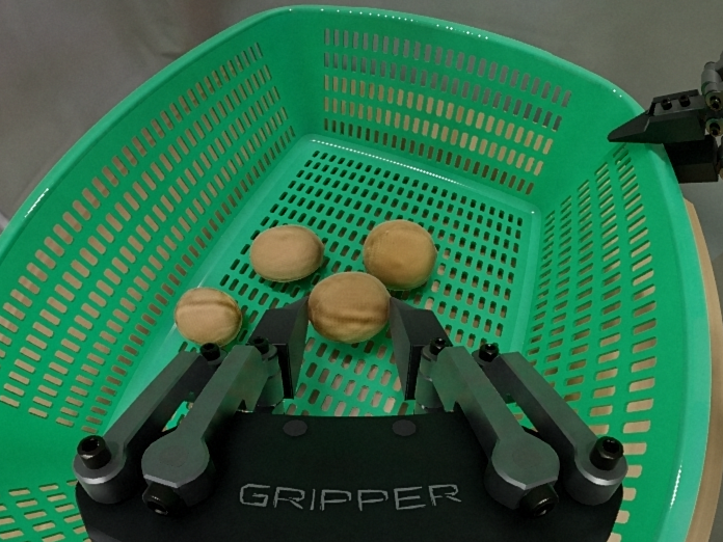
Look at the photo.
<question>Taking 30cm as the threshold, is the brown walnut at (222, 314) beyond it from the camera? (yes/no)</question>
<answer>no</answer>
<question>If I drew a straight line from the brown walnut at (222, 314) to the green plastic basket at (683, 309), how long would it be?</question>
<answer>about 18.3cm</answer>
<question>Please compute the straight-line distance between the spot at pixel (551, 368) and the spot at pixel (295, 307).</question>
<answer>about 11.4cm</answer>
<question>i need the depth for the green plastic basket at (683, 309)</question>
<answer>about 6.7cm</answer>
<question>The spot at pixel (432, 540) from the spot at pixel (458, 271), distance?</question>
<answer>about 16.5cm</answer>
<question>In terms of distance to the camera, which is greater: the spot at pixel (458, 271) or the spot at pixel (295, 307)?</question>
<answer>the spot at pixel (458, 271)</answer>
